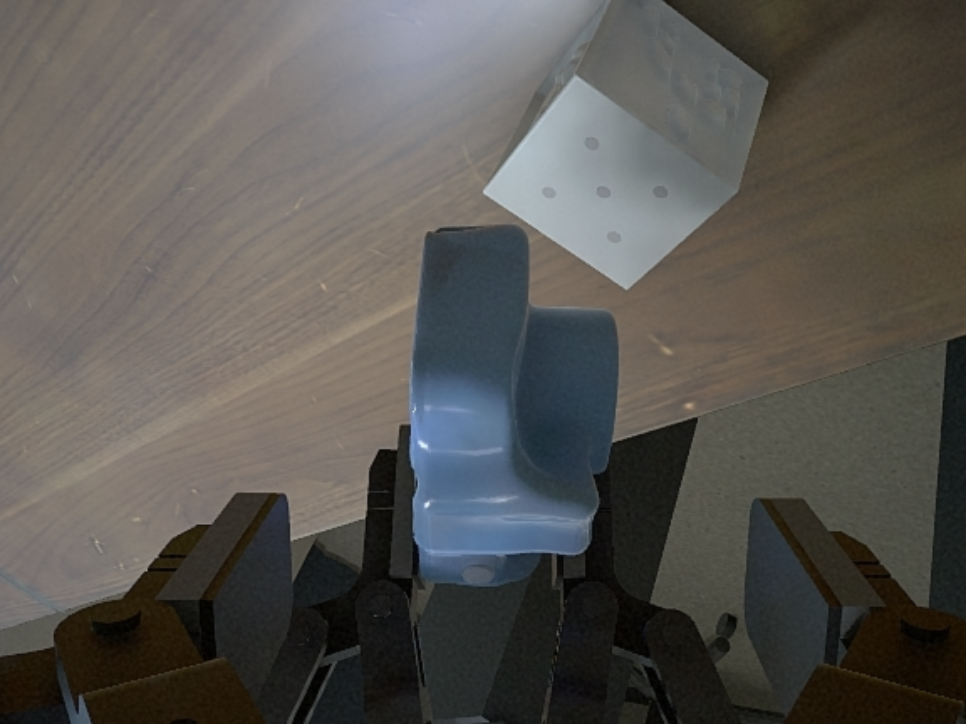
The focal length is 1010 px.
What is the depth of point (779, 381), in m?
0.393
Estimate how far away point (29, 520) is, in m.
0.761
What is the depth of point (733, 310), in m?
0.373
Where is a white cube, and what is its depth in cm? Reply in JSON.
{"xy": [659, 116], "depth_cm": 27.0}
